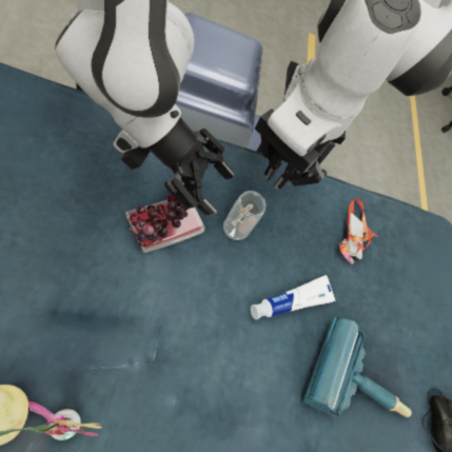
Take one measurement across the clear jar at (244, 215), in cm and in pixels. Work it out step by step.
Physical size ~ 5.5 cm
Edge pixels: (232, 207), (257, 224)
Size in the image = sqrt((257 - 232)**2 + (224 - 207)**2) = 30 px
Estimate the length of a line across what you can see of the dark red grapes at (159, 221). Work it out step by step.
Physical size ~ 6.0 cm
Edge pixels: (148, 206), (168, 233)
Size in the image = sqrt((168 - 148)**2 + (233 - 206)**2) = 34 px
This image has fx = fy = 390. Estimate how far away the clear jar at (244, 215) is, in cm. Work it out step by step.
Distance from the camera = focal length * physical size / size in the image = 390 * 5.5 / 30 = 71.5 cm
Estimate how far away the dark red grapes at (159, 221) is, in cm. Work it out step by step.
Distance from the camera = focal length * physical size / size in the image = 390 * 6.0 / 34 = 68.8 cm
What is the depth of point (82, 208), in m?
0.71
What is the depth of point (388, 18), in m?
0.39
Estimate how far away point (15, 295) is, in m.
0.62
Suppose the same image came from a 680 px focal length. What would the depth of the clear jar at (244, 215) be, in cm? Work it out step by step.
Distance from the camera = focal length * physical size / size in the image = 680 * 5.5 / 30 = 124.7 cm
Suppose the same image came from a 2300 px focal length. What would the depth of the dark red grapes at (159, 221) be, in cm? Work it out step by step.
Distance from the camera = focal length * physical size / size in the image = 2300 * 6.0 / 34 = 405.9 cm
